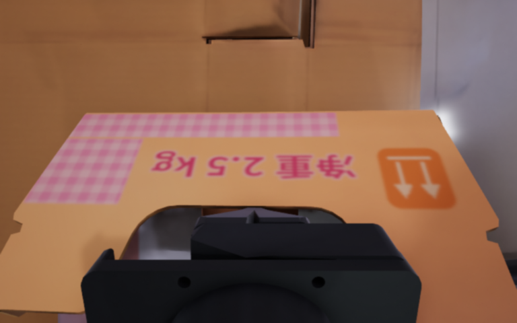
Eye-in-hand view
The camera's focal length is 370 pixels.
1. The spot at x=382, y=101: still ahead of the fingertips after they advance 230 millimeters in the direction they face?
nope
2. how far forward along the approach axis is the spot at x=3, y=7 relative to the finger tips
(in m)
0.165 meters
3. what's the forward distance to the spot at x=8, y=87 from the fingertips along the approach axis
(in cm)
14.4 centimeters
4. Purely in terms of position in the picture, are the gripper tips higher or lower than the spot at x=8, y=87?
lower
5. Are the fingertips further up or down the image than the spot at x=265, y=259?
up
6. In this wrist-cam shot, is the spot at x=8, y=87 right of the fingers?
nope
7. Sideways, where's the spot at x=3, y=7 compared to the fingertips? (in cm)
left: 23.0 centimeters
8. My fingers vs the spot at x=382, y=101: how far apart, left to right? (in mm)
right: 105 millimeters
